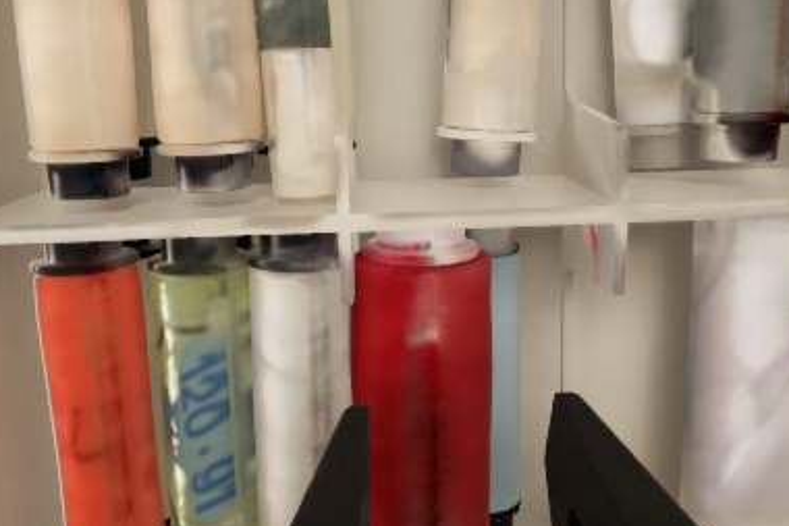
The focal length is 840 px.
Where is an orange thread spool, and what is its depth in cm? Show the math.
Position in the image: (100, 335)
Endpoints: (49, 405), (151, 394)
Size in the image = sqrt((151 - 49)^2 + (405 - 394)^2) = 103 px
Actual size ≈ 1.4 cm
Distance from the camera = focal length * actual size / size in the image = 840 * 1.4 / 103 = 11.4 cm
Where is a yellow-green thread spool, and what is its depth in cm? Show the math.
Position in the image: (219, 516)
Endpoints: (160, 398), (252, 394)
Size in the image = sqrt((252 - 160)^2 + (398 - 394)^2) = 92 px
Actual size ≈ 1.3 cm
Distance from the camera = focal length * actual size / size in the image = 840 * 1.3 / 92 = 11.9 cm
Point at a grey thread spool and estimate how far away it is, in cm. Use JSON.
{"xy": [736, 104], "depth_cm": 11.5}
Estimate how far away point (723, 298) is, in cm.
12.2
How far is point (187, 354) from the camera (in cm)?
11.8
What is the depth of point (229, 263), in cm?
11.8
